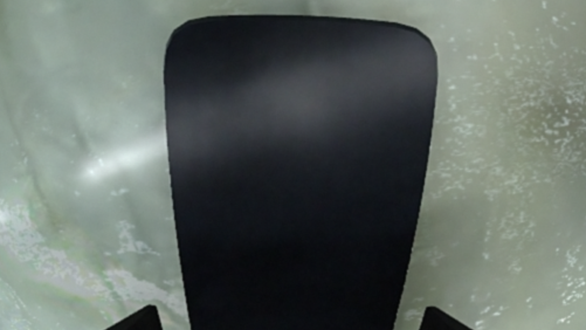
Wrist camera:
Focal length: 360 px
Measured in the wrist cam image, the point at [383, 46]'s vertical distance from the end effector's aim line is 84 mm up.
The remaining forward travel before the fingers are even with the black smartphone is 8 mm.
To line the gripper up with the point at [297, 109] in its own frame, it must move 67 mm up.
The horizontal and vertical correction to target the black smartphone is 8 mm left and 26 mm up.
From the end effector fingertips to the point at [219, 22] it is 92 mm.
